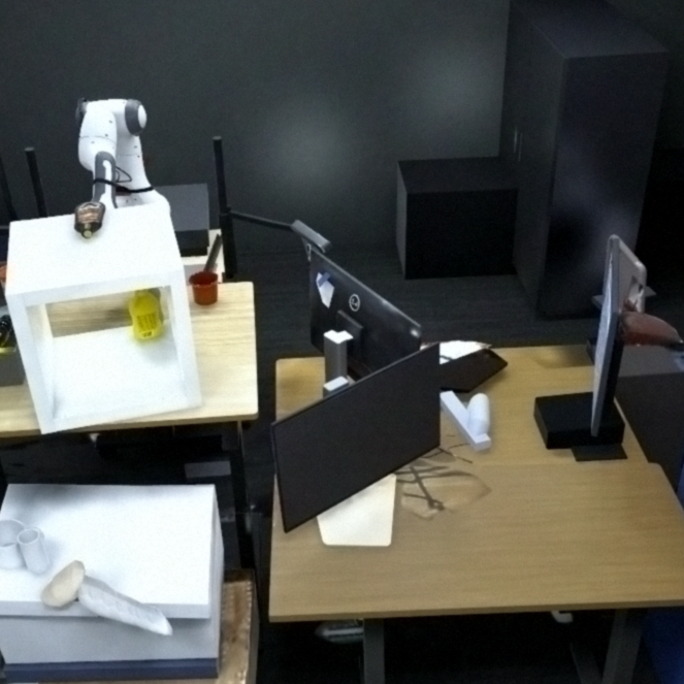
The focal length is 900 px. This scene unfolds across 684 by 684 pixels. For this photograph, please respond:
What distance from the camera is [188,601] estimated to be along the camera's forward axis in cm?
190.9

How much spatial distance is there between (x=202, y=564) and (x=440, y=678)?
121.0cm

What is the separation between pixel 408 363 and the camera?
7.517ft

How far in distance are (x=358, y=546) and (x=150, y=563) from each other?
562mm

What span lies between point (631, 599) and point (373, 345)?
2.990 feet

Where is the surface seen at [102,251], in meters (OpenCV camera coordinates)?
(-0.589, -0.224, 2.217)

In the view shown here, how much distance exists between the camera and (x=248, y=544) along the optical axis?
2.79 meters

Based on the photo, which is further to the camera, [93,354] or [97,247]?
[93,354]

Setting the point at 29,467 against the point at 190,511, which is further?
the point at 29,467

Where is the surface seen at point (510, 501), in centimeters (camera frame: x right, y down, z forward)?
(45.2, 43.0, 244.5)

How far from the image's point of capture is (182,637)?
2022 millimetres

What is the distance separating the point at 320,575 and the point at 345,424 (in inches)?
14.94

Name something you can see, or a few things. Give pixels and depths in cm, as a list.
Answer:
- red cup [208,293]: 275.5 cm
- yellow mustard bottle [145,312]: 250.2 cm
- white open shelf box [140,258]: 218.3 cm
- monitor [344,436]: 224.9 cm
- slim white cup [37,561]: 194.0 cm

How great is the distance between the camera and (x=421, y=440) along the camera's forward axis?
2.45 metres

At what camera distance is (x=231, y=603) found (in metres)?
2.29

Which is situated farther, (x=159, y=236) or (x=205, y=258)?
(x=205, y=258)

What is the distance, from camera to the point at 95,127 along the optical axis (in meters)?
2.69

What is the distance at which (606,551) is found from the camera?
2.29m
